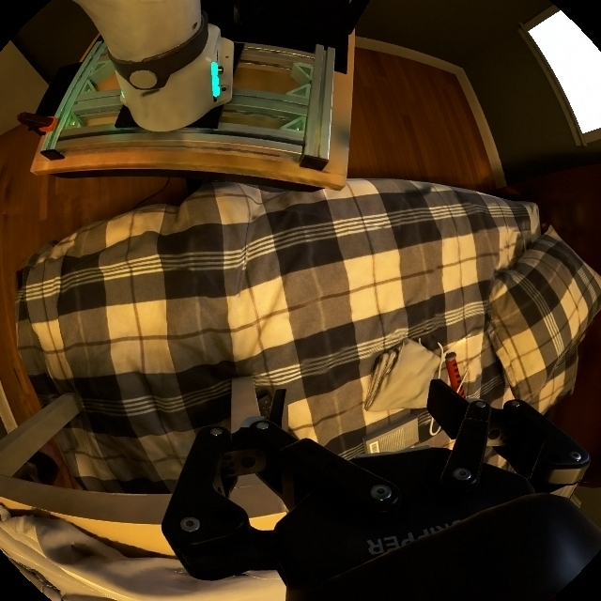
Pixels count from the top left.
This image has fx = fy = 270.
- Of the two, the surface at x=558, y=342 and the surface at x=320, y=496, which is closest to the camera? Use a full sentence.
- The nearer to the camera, of the surface at x=558, y=342 and the surface at x=320, y=496, is the surface at x=320, y=496.
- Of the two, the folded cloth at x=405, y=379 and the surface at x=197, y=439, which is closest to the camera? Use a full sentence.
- The nearer to the camera, of the folded cloth at x=405, y=379 and the surface at x=197, y=439, is the surface at x=197, y=439.
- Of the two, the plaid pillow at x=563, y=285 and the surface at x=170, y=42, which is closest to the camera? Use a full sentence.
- The nearer to the camera, of the plaid pillow at x=563, y=285 and the surface at x=170, y=42, is the surface at x=170, y=42.
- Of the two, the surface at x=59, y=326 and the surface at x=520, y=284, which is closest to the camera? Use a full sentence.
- The nearer to the camera, of the surface at x=59, y=326 and the surface at x=520, y=284, is the surface at x=59, y=326.
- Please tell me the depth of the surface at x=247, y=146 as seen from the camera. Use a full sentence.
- The surface at x=247, y=146 appears at a camera distance of 338 mm.
